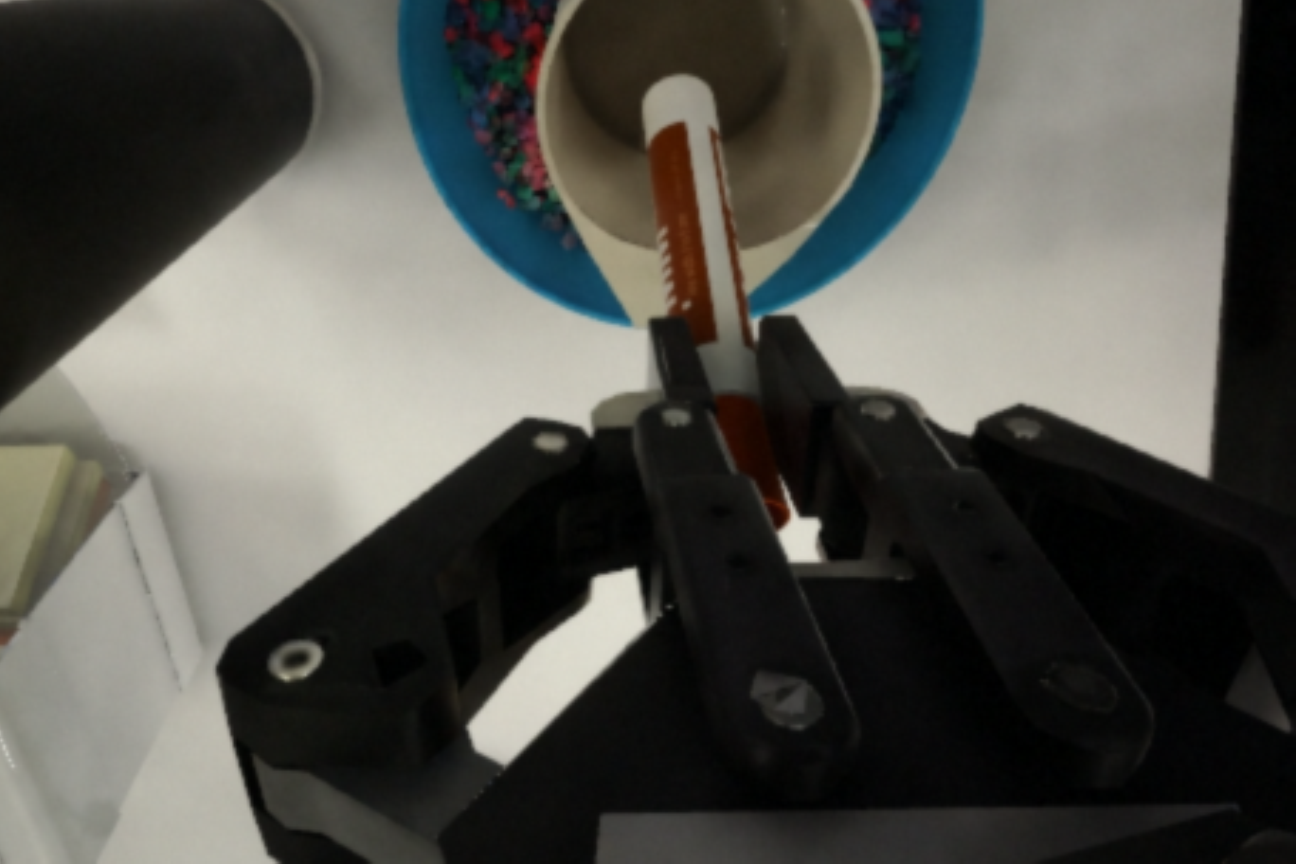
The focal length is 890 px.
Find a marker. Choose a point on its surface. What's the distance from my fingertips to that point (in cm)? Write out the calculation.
Where the fingertips would meet: pixel (719, 363), depth ~ 17.4 cm
Marker: pixel (729, 365), depth ~ 16.8 cm
Forward = object depth - fingertip depth = 16.8 - 17.4 = -0.6 cm
Right of the fingertips ~ 0.1 cm
Down from the fingertips ~ 0.1 cm
Distance = sqrt(forward**2 + right**2 + down**2) = sqrt((-0.6)**2 + 0.1**2 + 0.1**2) = 0.6 cm
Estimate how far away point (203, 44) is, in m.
0.247
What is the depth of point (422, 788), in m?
0.084
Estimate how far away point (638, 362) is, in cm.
39.4
